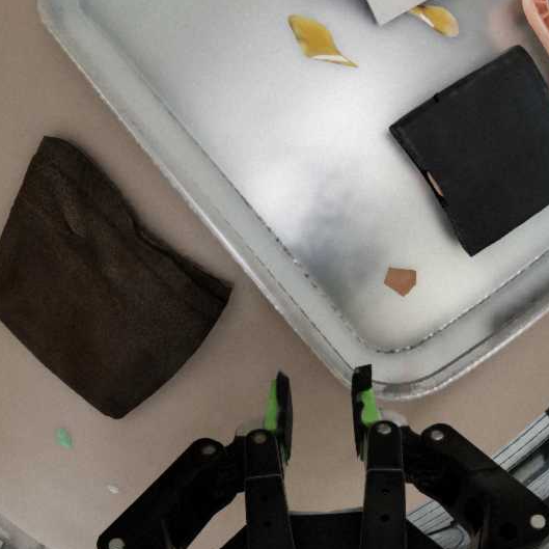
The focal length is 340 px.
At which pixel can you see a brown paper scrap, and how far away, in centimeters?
[403, 280], 18.4 centimeters

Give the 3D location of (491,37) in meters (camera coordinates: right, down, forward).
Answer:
(0.119, -0.137, 0.134)

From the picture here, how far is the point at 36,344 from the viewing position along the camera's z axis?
0.715 ft

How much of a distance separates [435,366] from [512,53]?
180 millimetres

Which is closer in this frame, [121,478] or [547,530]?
[547,530]

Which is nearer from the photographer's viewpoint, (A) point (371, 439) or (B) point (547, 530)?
(B) point (547, 530)

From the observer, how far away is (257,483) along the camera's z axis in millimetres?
88

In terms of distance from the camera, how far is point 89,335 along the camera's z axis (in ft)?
0.690

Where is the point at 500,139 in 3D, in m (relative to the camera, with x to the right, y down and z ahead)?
(0.109, -0.068, 0.133)

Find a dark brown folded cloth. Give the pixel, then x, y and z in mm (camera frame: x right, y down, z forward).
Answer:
[57, 295], at (-149, 12, 203)

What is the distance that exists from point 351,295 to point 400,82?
122 millimetres

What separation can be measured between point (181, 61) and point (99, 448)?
32.0 centimetres

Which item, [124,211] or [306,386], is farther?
[306,386]

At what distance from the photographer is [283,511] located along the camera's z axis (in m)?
0.078

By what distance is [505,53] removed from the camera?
0.119m

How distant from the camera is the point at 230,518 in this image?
0.282 m

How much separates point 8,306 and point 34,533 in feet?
1.857

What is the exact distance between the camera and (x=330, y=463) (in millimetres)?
241

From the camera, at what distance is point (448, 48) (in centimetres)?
14.1
